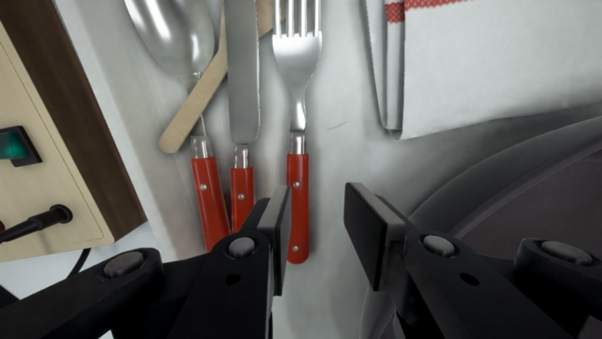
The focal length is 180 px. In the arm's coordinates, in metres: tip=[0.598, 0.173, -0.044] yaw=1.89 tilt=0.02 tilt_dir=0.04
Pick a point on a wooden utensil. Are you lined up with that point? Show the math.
Wooden utensil: pixel (200, 99)
Spot straight below the gripper: (312, 172)
Gap right in the picture ~ -0.068 m
Gap up in the picture ~ 0.049 m
Picture right, in the arm's axes = (cos(yaw), sin(yaw)) = (cos(1.89), sin(1.89)) = (-0.314, 0.949)
Picture up, in the arm's axes = (-sin(yaw), cos(yaw)) = (-0.949, -0.314)
Move = gap right * picture right + gap up * picture up = -0.068 * (-0.314, 0.949) + 0.049 * (-0.949, -0.314) = (-0.025, -0.080) m
New position = tip + move = (0.598, 0.173) + (-0.025, -0.080) = (0.573, 0.093) m
Length of the move = sqrt((-0.025)**2 + (-0.080)**2) = 0.084 m
Lined up (within 0.02 m)? 0.084 >= 0.02, so no
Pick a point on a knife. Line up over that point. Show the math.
Knife: pixel (245, 104)
Spot straight below the gripper: (312, 172)
Gap right in the picture ~ -0.041 m
Gap up in the picture ~ 0.046 m
Picture right, in the arm's axes = (cos(yaw), sin(yaw)) = (cos(1.89), sin(1.89)) = (-0.314, 0.949)
Picture up, in the arm's axes = (-sin(yaw), cos(yaw)) = (-0.949, -0.314)
Move = gap right * picture right + gap up * picture up = -0.041 * (-0.314, 0.949) + 0.046 * (-0.949, -0.314) = (-0.031, -0.053) m
New position = tip + move = (0.598, 0.173) + (-0.031, -0.053) = (0.567, 0.120) m
Length of the move = sqrt((-0.031)**2 + (-0.053)**2) = 0.061 m
Lined up to begin with (within 0.02 m)? 0.061 >= 0.02, so no
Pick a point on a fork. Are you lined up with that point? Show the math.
Fork: pixel (299, 58)
Spot straight below the gripper: (312, 172)
Gap right in the picture ~ -0.008 m
Gap up in the picture ~ 0.072 m
Picture right, in the arm's axes = (cos(yaw), sin(yaw)) = (cos(1.89), sin(1.89)) = (-0.314, 0.949)
Picture up, in the arm's axes = (-sin(yaw), cos(yaw)) = (-0.949, -0.314)
Move = gap right * picture right + gap up * picture up = -0.008 * (-0.314, 0.949) + 0.072 * (-0.949, -0.314) = (-0.066, -0.030) m
New position = tip + move = (0.598, 0.173) + (-0.066, -0.030) = (0.532, 0.143) m
Length of the move = sqrt((-0.066)**2 + (-0.030)**2) = 0.072 m
Lined up (within 0.02 m)? 0.072 >= 0.02, so no
